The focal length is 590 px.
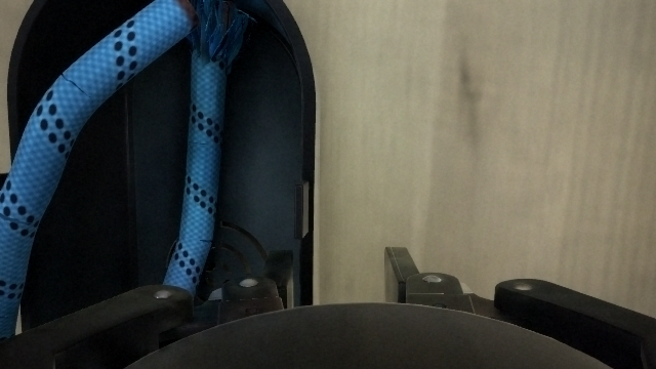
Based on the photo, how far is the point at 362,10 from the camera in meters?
0.221

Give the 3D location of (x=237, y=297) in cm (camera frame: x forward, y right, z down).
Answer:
(12.5, -1.9, 2.4)

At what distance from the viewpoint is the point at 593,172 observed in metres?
0.217

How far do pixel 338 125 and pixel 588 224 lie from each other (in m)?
0.100

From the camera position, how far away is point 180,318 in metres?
0.125

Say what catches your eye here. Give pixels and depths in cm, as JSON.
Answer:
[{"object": "blue rope", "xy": [34, 156], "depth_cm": 15.7}]

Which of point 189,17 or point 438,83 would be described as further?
point 438,83

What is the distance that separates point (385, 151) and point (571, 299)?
11.7cm

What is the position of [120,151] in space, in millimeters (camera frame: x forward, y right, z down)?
(232, -81, -13)

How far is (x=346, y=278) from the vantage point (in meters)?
0.234

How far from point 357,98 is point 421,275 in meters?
0.104

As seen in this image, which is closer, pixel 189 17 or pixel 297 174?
pixel 189 17

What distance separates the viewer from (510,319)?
12.4 centimetres

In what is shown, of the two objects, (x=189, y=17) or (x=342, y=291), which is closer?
(x=189, y=17)

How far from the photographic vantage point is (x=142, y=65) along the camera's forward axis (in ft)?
0.537

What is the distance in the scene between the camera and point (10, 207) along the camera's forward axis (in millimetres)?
160

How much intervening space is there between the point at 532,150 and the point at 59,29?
0.550 feet

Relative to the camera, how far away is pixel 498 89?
8.57 inches
